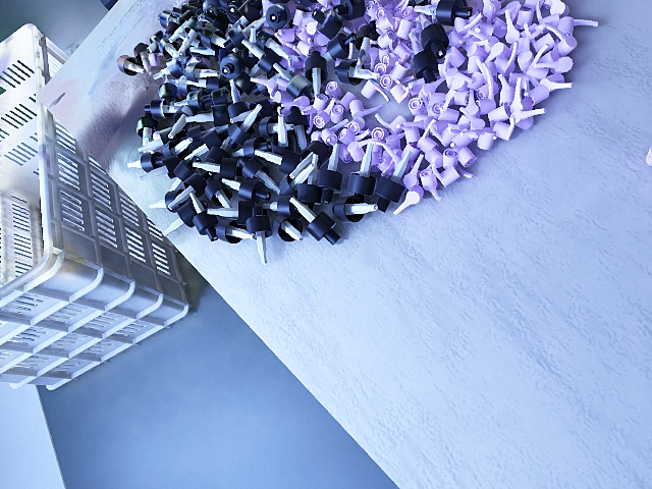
Query: Where along the depth axis is pixel (117,7), counting from the camera? Report lengths in centimetres.
Result: 88.9 cm
Query: Where along the depth axis is pixel (248,405), counting from the camera? Report lengths in centimetres.
Result: 95.8 cm
Query: Where along the depth axis is pixel (411,243), counting from the camera? Report lengths in centimetres.
Result: 50.2 cm
Query: Where along the depth axis is pixel (286,359), counting from the camera? Report lengths in centimetres.
Result: 51.1 cm
Query: Where along the depth axis is pixel (63,122), counting from the camera? Report lengths in centimetres.
Result: 82.7 cm
Query: Where along the depth axis is pixel (301,390), counting from the camera? Report lengths in centimetres.
Result: 92.6 cm
Query: Quick check: how far is pixel (74,369) from pixel (248,405)? Report lengths in centimetres.
Result: 47.8 cm
Query: Quick one: depth of pixel (74,369)? Report lengths in centimetres.
Result: 112.2 cm
